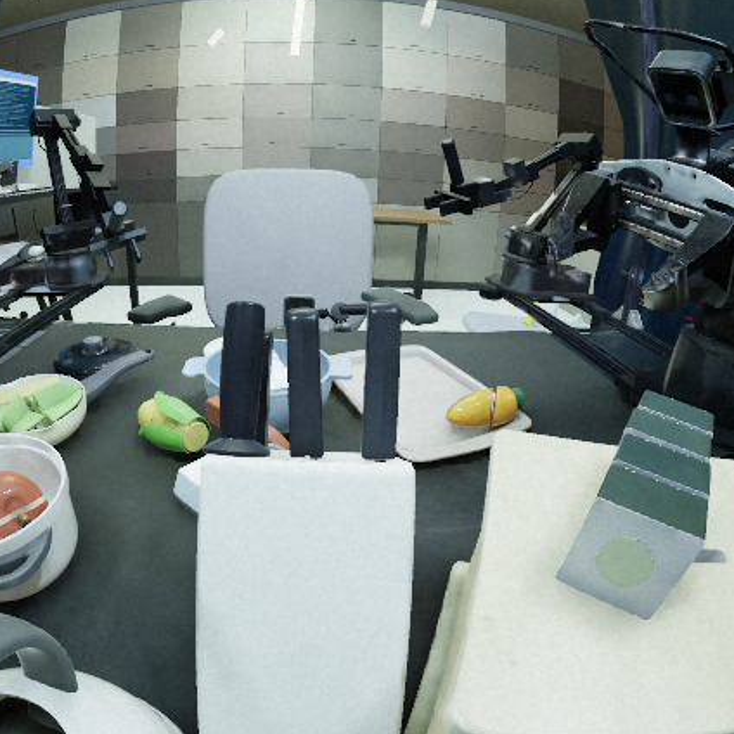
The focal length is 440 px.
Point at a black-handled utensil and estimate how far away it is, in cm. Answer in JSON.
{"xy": [236, 357], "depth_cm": 14.7}
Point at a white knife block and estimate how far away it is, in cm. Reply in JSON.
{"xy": [300, 634], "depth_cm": 11.6}
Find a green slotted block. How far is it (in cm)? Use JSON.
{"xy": [627, 565], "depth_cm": 8.9}
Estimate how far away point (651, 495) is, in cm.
9.2
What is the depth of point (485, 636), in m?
0.093
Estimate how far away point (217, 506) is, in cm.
12.7
